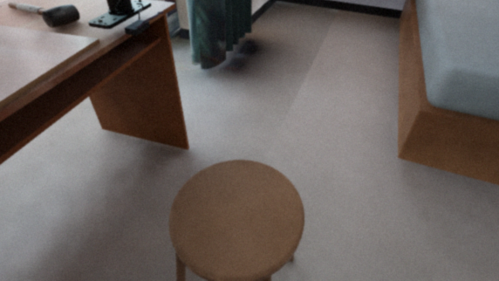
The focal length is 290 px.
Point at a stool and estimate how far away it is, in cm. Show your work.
Position in the image: (239, 203)
Edge pixels: (169, 220), (304, 220)
Apparent size = 304 − 169 = 135 px
Actual size ≈ 31.1 cm
Depth = focal length × actual size / apparent size = 290 × 31.1 / 135 = 66.8 cm
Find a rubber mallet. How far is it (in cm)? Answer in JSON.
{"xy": [62, 13], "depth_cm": 83.1}
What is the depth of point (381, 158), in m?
1.443
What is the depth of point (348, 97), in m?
1.843
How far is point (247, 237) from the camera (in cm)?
64.4
